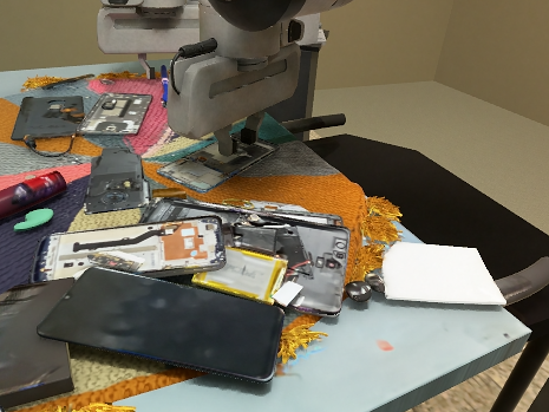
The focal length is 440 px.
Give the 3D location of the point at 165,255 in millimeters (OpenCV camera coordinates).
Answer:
(-90, 41, 366)

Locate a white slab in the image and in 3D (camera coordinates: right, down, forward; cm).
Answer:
[465, 285], at (16.0, 6.6, 37.1)

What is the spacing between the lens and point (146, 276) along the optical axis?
0.349m

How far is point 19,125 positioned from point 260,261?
16.83 inches

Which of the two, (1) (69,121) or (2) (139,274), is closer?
(2) (139,274)

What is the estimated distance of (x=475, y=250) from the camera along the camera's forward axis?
0.412m

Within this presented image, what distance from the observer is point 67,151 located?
21.08 inches

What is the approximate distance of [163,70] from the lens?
31.61 inches

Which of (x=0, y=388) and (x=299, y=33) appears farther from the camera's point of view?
(x=299, y=33)

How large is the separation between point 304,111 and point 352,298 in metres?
0.821

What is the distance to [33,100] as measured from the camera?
0.668 m

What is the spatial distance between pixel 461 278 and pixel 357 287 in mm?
98

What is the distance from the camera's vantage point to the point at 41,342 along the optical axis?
28.4 centimetres

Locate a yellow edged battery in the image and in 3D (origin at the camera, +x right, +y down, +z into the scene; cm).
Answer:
(243, 275), at (-2.5, 5.6, 35.6)

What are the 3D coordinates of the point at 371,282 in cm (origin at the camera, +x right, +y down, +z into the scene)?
(7.8, 6.2, 35.8)

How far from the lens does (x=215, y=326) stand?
30.9 centimetres

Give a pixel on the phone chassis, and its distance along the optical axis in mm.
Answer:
(181, 250), 370 mm

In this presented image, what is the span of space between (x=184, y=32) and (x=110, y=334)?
1.881ft

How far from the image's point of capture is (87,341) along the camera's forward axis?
0.283 metres

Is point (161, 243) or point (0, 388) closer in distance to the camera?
point (0, 388)

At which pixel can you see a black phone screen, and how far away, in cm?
(146, 322), 30.3 cm
